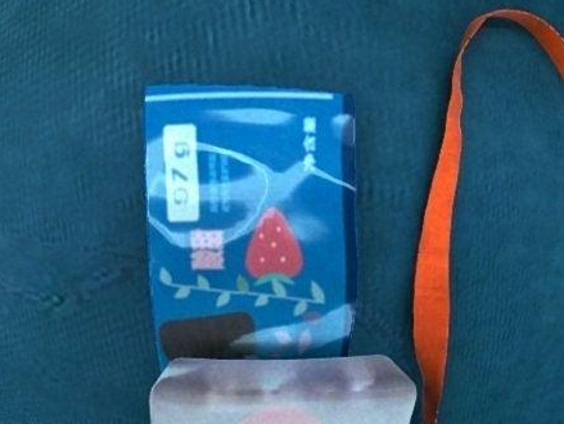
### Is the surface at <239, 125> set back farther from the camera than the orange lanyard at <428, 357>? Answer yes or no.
no

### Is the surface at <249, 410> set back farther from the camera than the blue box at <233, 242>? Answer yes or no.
no

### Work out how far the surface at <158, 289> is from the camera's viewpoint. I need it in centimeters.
9.0 cm

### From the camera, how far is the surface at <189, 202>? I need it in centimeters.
9.1 cm

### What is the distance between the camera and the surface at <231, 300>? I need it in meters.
0.093 m

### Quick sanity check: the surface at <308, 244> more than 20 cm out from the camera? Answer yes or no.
no

